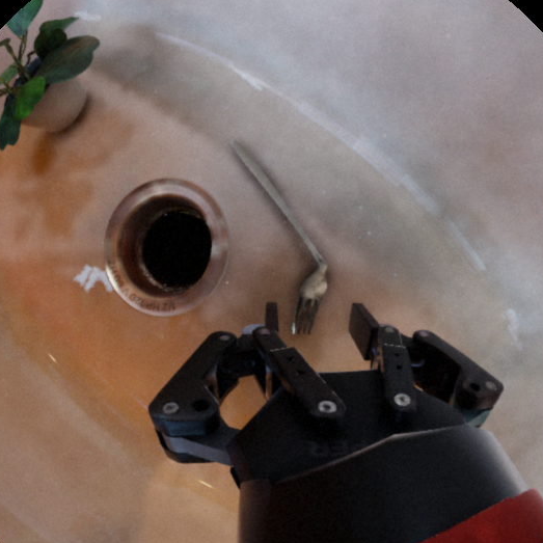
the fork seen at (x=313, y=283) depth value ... 18.5 cm
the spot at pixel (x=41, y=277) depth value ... 18.9 cm
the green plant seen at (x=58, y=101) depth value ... 14.0 cm
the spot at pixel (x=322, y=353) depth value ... 19.7 cm
